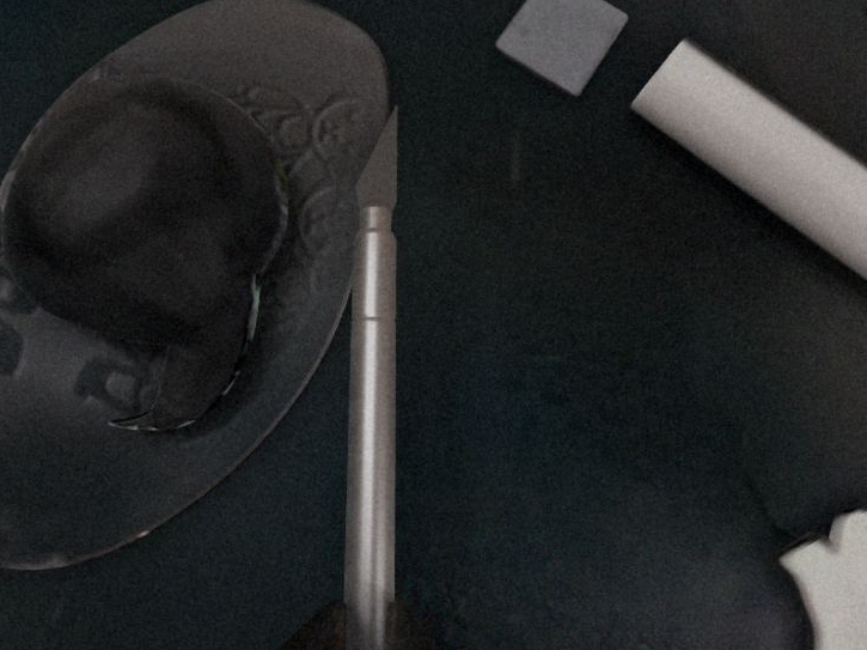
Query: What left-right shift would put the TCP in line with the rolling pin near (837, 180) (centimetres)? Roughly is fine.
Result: 12 cm right
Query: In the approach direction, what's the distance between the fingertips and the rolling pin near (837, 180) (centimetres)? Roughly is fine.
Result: ~9 cm
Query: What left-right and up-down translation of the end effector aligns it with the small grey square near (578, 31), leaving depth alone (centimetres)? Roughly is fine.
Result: 6 cm right, 8 cm up
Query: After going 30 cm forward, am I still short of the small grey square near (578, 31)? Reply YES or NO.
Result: NO
